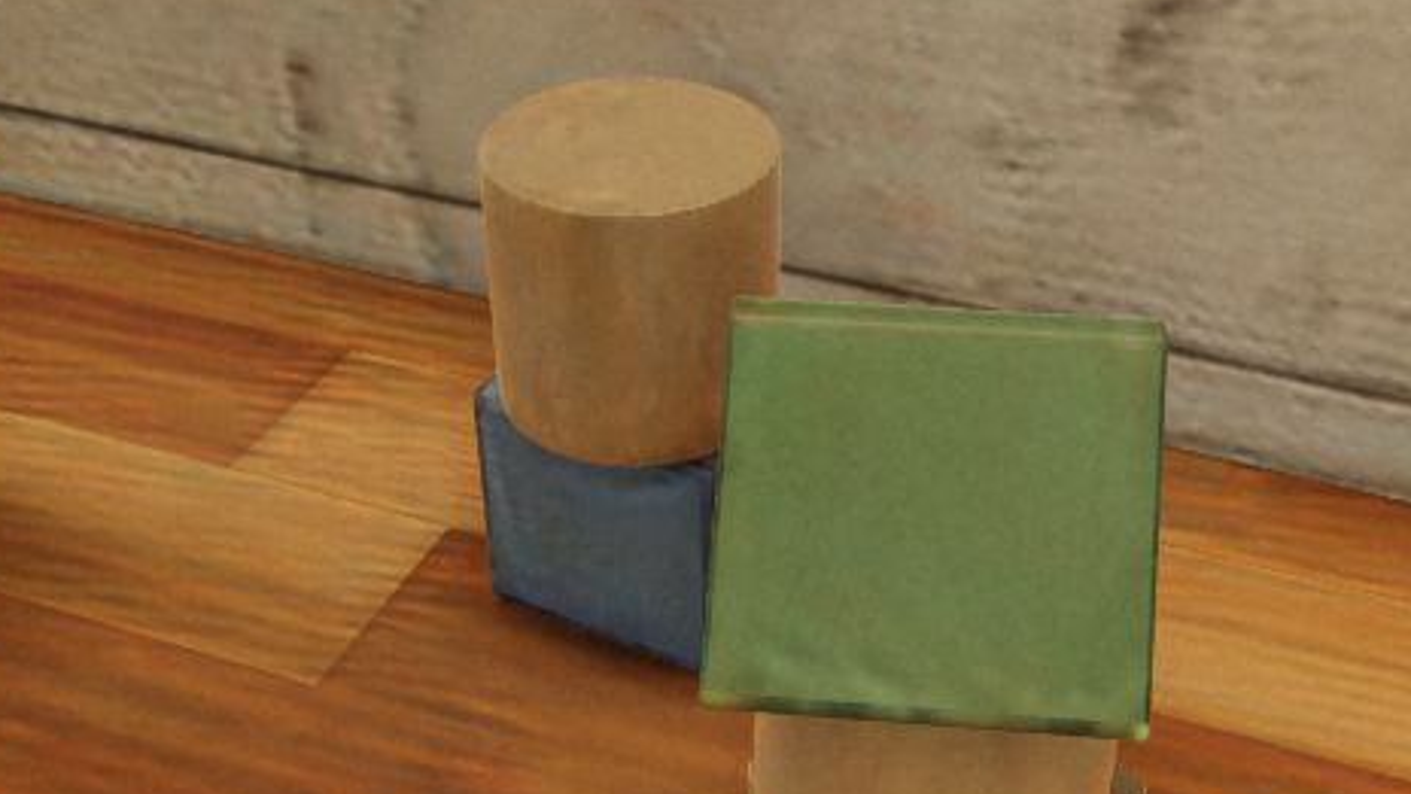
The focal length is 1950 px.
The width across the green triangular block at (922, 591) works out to 3 cm.
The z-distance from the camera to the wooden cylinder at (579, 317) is 18 cm.
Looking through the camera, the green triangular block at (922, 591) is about 13 cm away.
